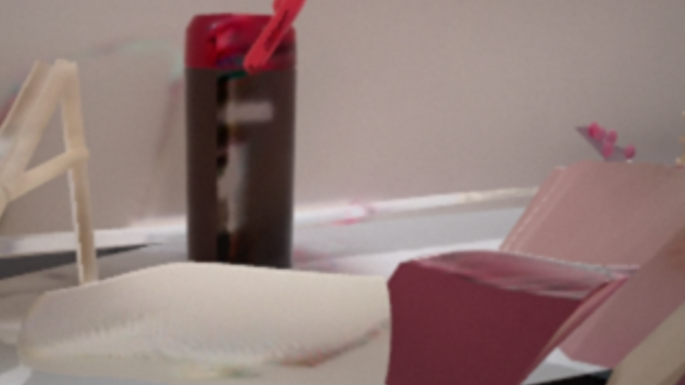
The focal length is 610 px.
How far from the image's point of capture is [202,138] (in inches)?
12.96

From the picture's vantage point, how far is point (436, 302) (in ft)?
0.866

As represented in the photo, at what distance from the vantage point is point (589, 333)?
31.3 cm

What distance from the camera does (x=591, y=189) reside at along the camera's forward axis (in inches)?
13.94

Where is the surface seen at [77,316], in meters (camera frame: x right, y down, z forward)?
(-0.112, 0.052, 0.247)

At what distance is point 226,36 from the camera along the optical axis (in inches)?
12.28

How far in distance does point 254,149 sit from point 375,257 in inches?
6.04

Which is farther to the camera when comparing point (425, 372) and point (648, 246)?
point (648, 246)

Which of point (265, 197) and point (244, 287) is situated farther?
point (265, 197)

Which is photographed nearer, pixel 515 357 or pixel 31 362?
pixel 515 357

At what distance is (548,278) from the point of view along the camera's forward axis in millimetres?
238

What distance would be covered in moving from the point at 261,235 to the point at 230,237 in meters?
0.017

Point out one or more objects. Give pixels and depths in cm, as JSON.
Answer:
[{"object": "red capped dark bottle", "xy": [257, 211], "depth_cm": 33.8}]

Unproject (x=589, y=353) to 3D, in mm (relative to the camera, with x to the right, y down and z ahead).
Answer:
(118, 77, 315)

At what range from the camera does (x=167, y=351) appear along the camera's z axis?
0.242 m

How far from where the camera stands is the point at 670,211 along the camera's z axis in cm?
30.1

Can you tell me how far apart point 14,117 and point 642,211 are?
0.301 metres

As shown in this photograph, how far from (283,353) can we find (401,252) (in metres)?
0.222
